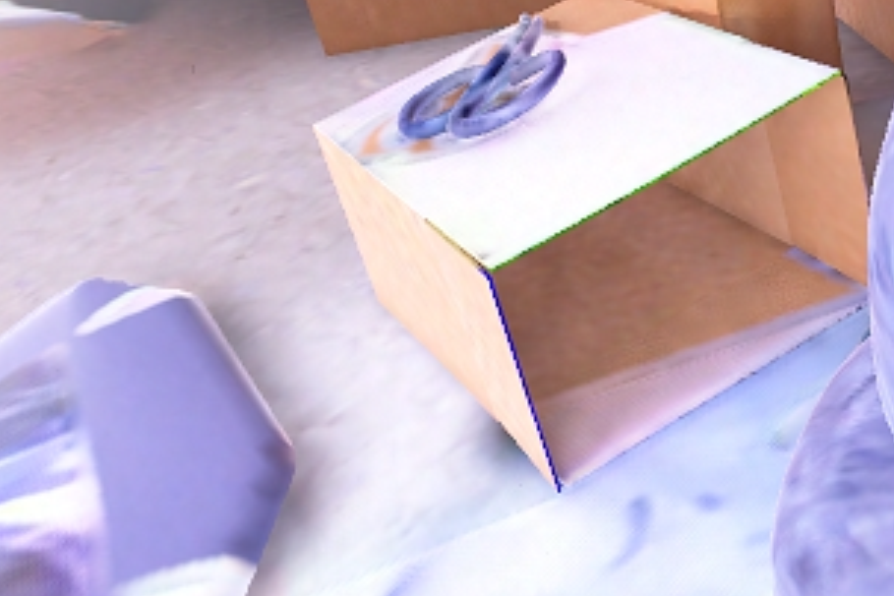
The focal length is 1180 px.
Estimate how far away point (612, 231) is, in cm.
111.1
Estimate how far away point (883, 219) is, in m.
0.405
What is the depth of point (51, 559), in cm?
86.0
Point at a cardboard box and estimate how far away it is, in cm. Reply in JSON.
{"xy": [709, 219], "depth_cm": 108.0}
